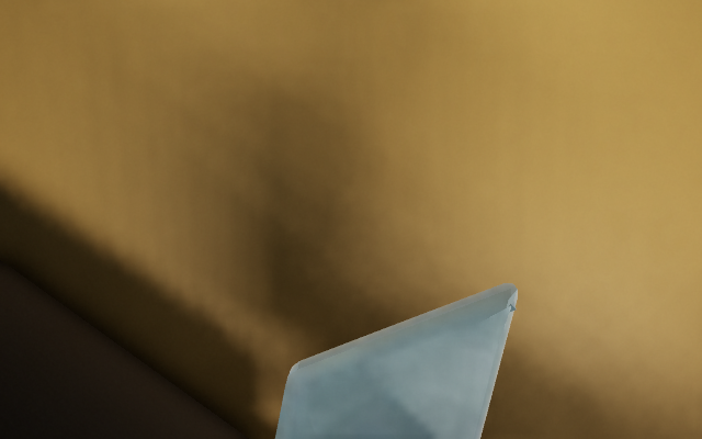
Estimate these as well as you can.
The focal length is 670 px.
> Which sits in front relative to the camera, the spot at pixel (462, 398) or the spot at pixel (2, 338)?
the spot at pixel (462, 398)
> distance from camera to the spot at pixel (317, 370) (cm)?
about 9.8 cm
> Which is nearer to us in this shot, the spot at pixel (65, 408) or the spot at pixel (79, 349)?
the spot at pixel (65, 408)
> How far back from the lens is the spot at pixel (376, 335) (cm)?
about 10.0 cm
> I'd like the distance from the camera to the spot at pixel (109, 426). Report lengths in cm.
about 15.9 cm
